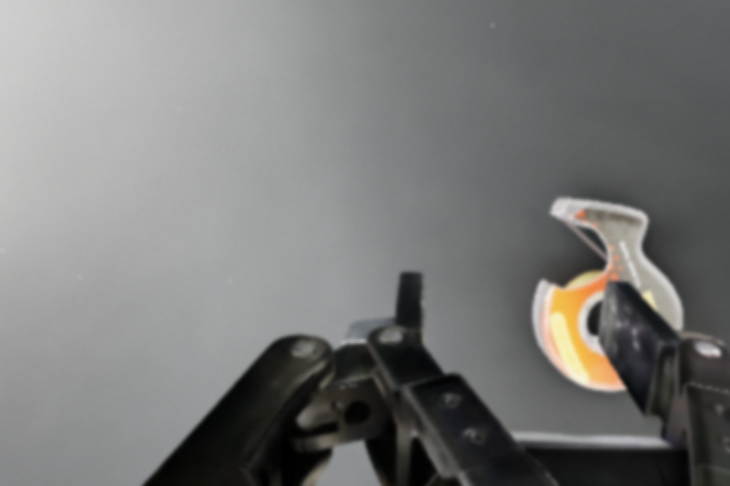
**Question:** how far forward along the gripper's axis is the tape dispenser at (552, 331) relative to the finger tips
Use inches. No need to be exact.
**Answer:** 3 in in the pointing direction.

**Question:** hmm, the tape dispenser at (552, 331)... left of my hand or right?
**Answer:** The tape dispenser at (552, 331)? right.

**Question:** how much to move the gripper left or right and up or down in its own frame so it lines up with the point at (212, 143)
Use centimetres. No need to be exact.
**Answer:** It's 13 cm left and 3 cm up in the gripper's frame.

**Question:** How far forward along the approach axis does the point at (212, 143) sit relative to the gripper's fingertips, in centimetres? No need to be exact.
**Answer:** About 10 cm along the axis.

